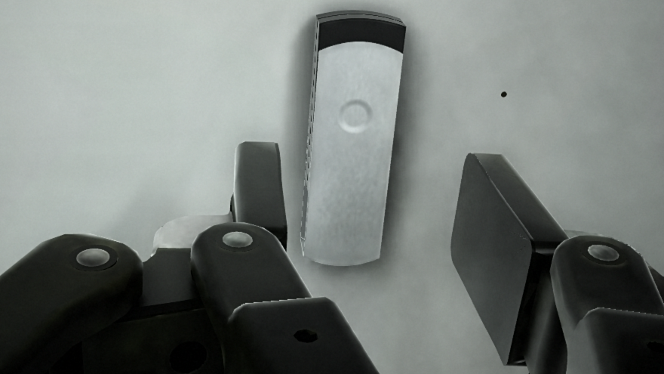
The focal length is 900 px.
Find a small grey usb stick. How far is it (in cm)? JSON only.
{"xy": [337, 165], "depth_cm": 18.9}
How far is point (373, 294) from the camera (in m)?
0.215
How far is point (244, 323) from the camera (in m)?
0.094
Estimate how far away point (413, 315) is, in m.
0.218
